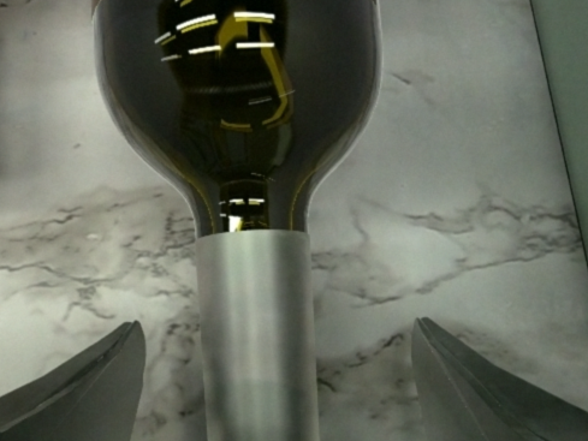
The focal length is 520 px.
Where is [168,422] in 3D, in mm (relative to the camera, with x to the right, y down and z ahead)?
(-38, 62, 159)

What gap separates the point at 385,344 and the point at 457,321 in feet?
0.08

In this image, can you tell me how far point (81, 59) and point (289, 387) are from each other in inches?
5.40

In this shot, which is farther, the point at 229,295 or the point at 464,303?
the point at 464,303

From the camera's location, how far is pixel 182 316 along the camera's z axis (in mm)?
166

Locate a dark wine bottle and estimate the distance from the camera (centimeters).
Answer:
(217, 89), 11.0 centimeters

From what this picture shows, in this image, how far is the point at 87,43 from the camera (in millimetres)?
188

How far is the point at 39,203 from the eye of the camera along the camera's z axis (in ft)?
0.57

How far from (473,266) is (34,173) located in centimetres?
14.8

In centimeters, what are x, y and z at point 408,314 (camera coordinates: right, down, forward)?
(3.6, 3.0, 16.5)

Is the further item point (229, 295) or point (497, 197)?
point (497, 197)

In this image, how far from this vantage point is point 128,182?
17.6 centimetres

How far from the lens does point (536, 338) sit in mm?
162

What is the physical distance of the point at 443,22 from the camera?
18.7cm

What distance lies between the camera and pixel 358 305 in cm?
16.6

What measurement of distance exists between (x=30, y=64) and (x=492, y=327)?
0.18m

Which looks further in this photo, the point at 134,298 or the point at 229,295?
the point at 134,298

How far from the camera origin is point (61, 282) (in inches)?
6.67
